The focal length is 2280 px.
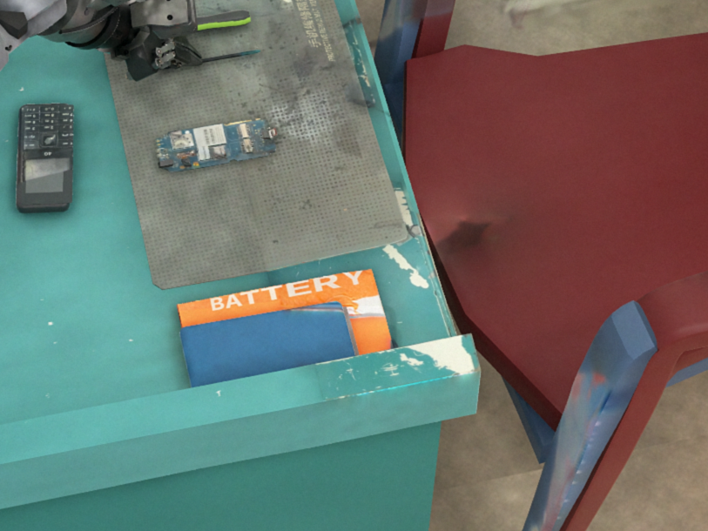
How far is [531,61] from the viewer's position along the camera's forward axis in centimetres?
280.6

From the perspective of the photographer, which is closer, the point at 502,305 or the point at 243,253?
the point at 243,253

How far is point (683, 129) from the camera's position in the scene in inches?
108.59

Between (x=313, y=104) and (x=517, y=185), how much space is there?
0.439m

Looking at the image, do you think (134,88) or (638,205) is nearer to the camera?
(134,88)

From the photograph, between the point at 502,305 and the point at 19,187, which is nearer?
the point at 19,187

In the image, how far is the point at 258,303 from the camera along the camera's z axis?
2207mm

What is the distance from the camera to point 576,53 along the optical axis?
2.814 m

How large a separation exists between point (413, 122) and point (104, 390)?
718mm

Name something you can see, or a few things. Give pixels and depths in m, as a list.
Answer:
- blue circuit board (212,144): 2.316 m
- black keypad phone (46,144): 2.299 m

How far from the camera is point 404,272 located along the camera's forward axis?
2.249m

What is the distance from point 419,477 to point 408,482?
0.043ft

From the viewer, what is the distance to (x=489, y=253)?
8.734 feet

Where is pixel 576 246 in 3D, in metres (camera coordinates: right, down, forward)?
(0.260, -0.022, 2.669)

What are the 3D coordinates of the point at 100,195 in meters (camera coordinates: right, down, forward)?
(-0.254, -0.070, 2.288)

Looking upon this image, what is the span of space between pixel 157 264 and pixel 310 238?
0.154m

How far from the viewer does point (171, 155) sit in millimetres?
2310

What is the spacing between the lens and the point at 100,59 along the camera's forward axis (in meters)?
2.373
